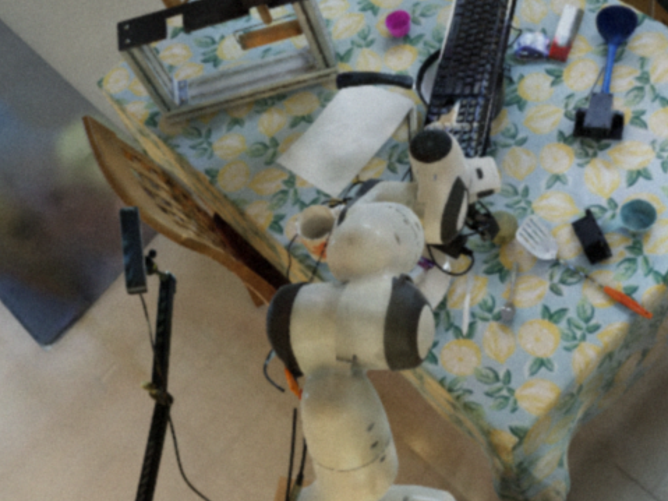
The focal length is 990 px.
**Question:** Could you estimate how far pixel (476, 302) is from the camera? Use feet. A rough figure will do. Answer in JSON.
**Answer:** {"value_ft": 6}

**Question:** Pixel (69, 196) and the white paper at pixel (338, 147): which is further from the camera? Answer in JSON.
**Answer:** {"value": "pixel (69, 196)"}

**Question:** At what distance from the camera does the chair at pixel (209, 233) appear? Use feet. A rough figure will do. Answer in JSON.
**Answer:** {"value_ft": 8}

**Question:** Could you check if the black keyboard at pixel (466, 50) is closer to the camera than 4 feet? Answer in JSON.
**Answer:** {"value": false}

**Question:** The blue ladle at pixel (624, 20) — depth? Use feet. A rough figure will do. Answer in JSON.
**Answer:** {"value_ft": 7}

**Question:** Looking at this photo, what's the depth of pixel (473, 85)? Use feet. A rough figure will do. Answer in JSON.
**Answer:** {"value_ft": 7}

